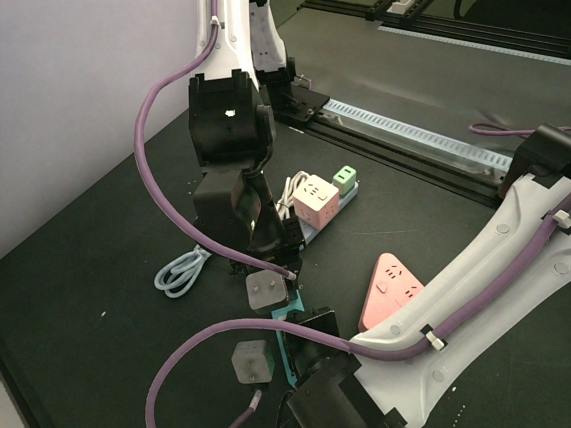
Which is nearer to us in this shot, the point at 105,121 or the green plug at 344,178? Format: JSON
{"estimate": "green plug at 344,178"}
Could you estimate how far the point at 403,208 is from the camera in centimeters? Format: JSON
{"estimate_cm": 56.2}
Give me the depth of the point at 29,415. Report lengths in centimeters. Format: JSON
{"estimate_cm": 47.6}
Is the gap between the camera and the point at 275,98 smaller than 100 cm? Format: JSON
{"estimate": true}
